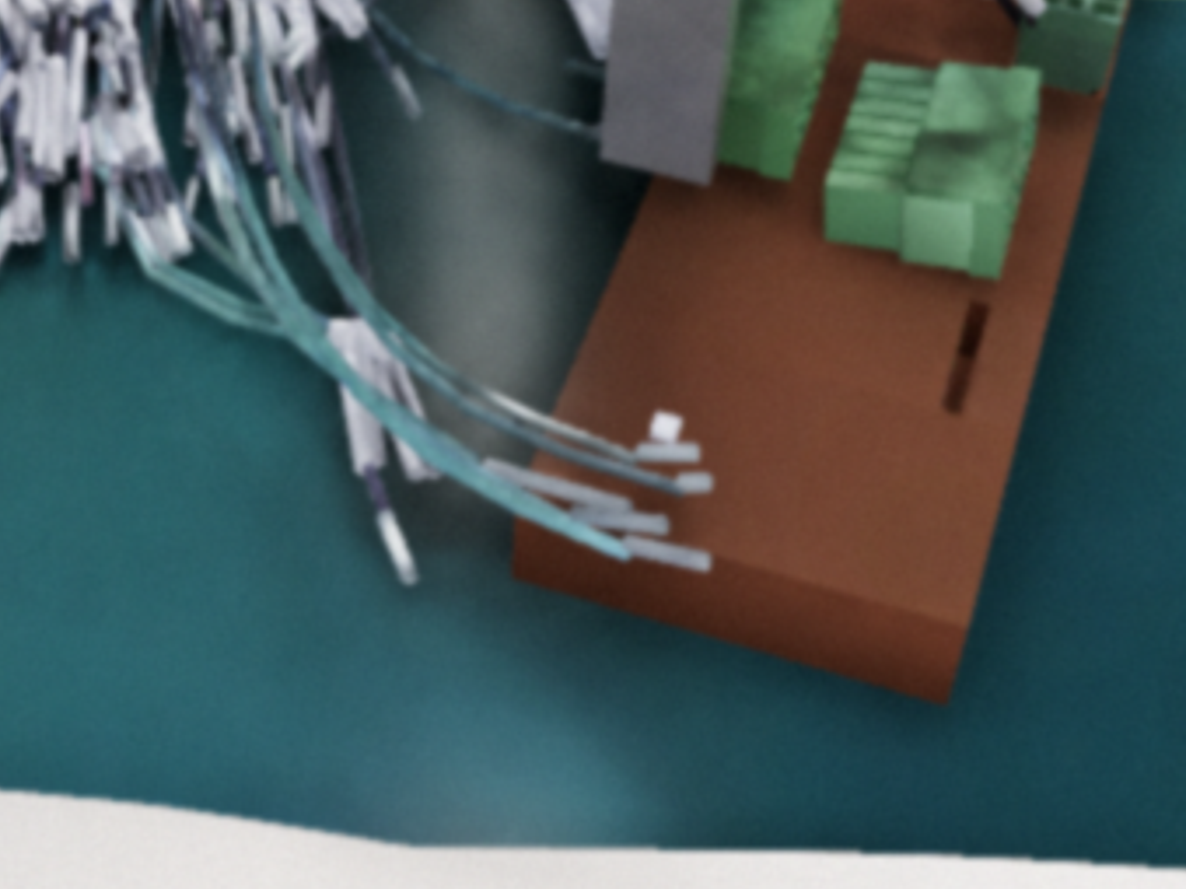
### In the real world, how wide is the green plug located at (x=897, y=183) in centimeters? Leave out the unit.
2.2

